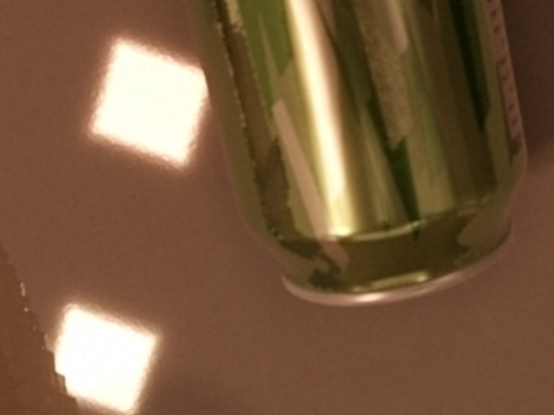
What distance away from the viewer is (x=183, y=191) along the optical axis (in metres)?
0.320

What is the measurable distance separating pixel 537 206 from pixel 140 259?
0.106 meters

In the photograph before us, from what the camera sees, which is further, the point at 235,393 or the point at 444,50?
the point at 235,393

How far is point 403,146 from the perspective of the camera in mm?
238

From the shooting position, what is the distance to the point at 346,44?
0.231m

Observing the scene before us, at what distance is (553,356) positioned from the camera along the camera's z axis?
0.316m

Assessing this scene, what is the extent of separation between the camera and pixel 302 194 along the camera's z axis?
0.245m

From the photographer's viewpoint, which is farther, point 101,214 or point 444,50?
point 101,214

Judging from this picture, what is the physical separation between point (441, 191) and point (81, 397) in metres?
0.149

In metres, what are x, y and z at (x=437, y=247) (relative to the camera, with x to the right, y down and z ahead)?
(0.033, 0.008, 0.249)

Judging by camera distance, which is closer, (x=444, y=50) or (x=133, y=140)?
(x=444, y=50)

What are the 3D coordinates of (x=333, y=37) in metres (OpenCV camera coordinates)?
(0.011, -0.032, 0.231)

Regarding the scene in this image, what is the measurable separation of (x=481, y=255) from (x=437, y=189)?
2.5 centimetres

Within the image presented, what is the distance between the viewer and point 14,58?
315 millimetres

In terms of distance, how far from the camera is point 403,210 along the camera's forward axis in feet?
0.793

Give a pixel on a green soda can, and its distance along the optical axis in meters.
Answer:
(411,43), 0.233 meters

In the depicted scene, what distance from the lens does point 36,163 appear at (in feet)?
1.065
